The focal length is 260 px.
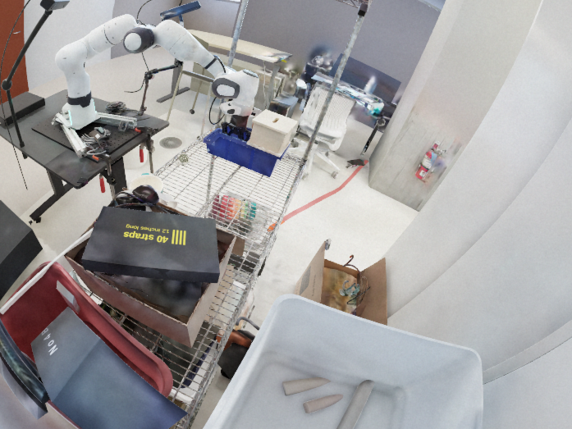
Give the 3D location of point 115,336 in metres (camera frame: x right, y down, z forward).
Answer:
(-0.342, 0.247, 0.412)

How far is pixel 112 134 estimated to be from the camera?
97.8 cm

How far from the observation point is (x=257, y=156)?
42.24 inches

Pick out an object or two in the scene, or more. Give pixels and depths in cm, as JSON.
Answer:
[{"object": "dark blue-grey box", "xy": [125, 422], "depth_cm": 21.7}, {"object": "blue plastic bin", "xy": [244, 154], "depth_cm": 108.6}, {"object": "white chair", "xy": [339, 102], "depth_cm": 207.1}, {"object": "wooden box", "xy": [265, 129], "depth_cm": 97.2}, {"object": "black box", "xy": [158, 258], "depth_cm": 42.6}]

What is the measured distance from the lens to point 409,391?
466 mm

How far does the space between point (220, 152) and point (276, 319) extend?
0.876 meters

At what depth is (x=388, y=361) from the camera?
0.435 meters

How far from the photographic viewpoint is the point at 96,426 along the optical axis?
0.586ft

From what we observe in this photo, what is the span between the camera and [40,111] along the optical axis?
0.967m

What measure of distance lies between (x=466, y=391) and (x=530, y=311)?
0.844ft

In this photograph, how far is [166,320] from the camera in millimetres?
432

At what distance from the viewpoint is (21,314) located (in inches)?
12.17

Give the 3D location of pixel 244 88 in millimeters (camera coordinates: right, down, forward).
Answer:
(-157, -478, 917)

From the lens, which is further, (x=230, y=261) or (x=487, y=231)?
(x=230, y=261)

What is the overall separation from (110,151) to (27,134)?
0.599 metres

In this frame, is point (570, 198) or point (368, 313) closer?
point (570, 198)

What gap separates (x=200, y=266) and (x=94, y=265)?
197mm
